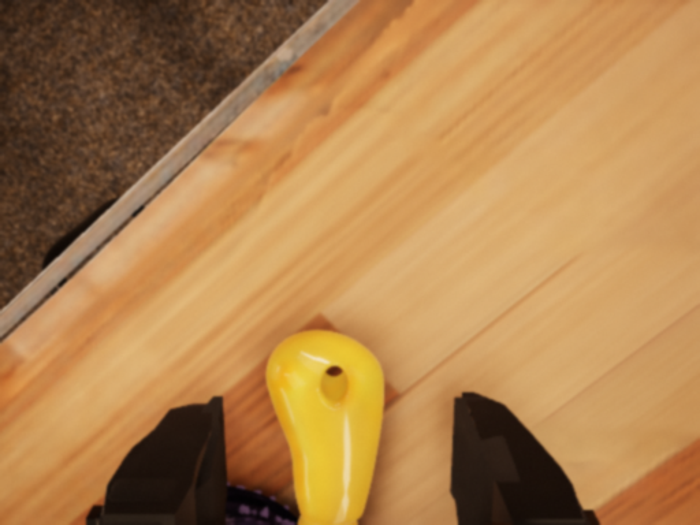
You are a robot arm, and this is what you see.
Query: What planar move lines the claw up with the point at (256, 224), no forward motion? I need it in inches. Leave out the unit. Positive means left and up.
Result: 0.8, 1.8
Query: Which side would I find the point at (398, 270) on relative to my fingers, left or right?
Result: right
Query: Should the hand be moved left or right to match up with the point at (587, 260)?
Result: right
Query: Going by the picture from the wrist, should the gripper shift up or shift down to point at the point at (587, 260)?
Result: up
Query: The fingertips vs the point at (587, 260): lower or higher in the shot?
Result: lower
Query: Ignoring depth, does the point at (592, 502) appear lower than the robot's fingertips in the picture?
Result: yes
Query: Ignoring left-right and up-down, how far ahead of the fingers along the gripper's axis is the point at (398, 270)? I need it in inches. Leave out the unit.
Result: 0.7
